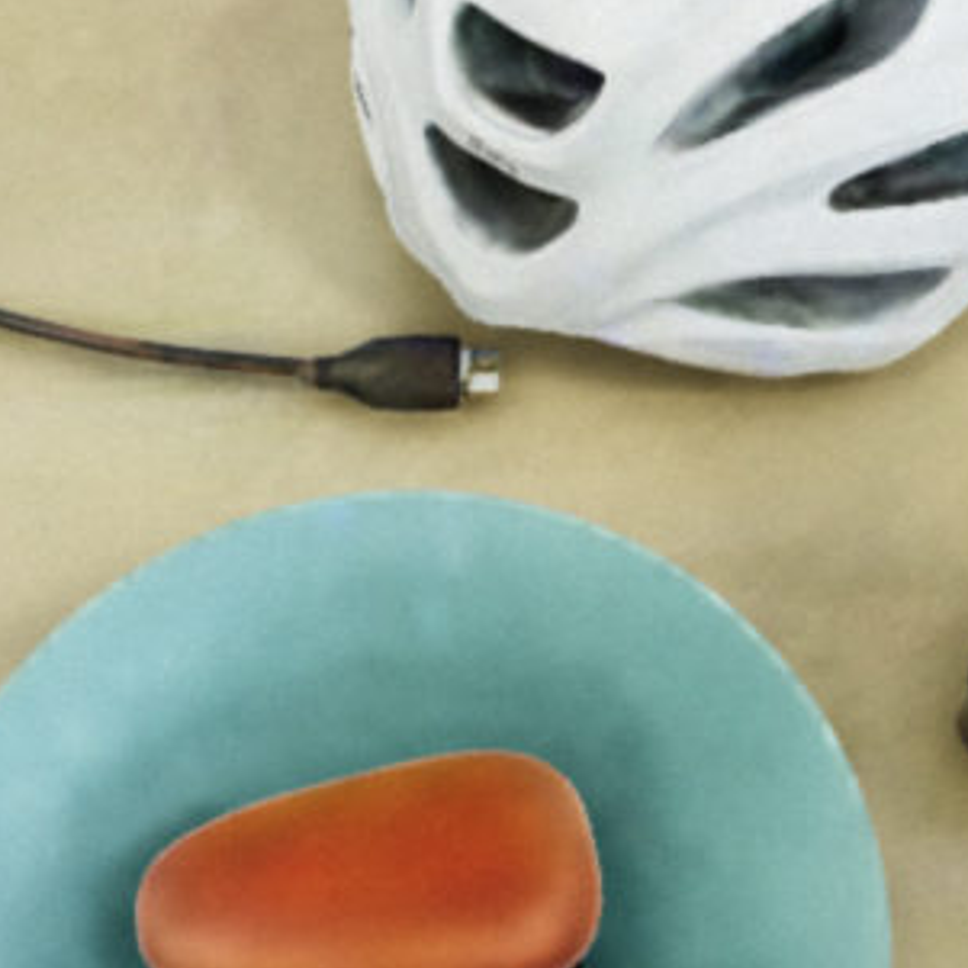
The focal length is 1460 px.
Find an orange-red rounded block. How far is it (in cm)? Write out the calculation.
Location: (509, 863)
Edge pixels: (138, 931), (596, 855)
Size in the image = √((596 − 138)² + (931 − 855)²) = 464 px
Physical size ≈ 8.7 cm
Distance from the camera = focal length × physical size / size in the image = 1460 × 8.7 / 464 = 27.4 cm
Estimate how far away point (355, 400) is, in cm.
38.3
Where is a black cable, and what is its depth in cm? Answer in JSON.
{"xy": [406, 381], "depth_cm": 37.6}
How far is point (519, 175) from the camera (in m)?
0.34
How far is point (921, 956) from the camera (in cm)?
32.0
